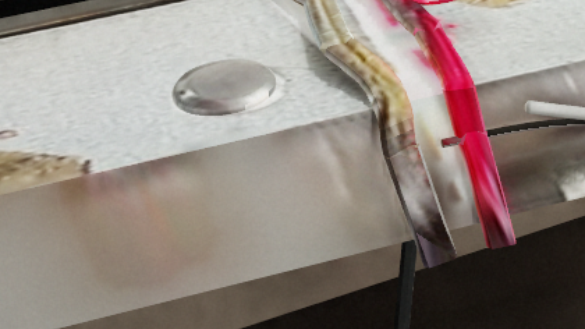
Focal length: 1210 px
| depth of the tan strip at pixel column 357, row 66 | 291 mm |
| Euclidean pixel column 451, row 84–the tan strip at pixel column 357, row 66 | 24 mm |
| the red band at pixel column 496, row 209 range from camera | 303 mm |
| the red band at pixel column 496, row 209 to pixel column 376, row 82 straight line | 47 mm |
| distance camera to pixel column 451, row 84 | 282 mm |
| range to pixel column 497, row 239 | 307 mm |
